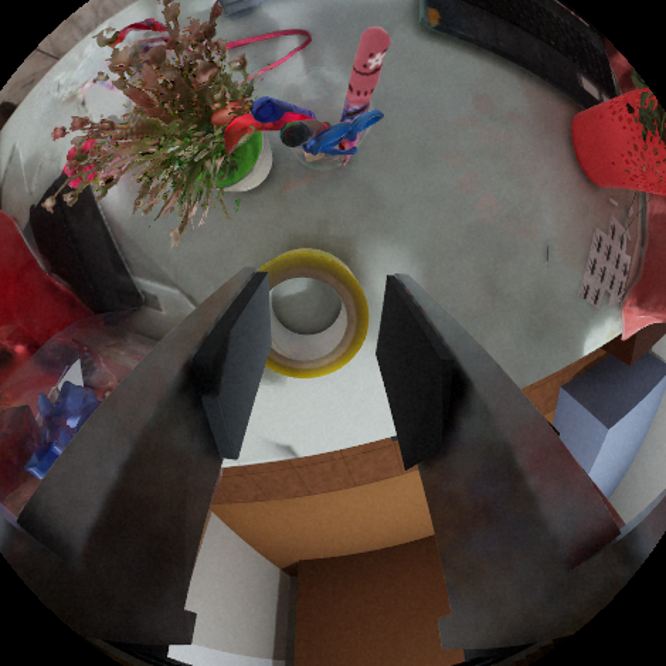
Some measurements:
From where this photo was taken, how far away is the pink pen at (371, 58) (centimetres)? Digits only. 10.6
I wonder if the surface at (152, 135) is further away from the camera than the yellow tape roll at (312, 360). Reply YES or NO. NO.
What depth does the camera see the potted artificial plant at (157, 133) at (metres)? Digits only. 0.103
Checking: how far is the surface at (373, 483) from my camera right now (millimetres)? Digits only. 1575
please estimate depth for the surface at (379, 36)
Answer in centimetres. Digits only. 8.9
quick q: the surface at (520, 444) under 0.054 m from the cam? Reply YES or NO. YES.
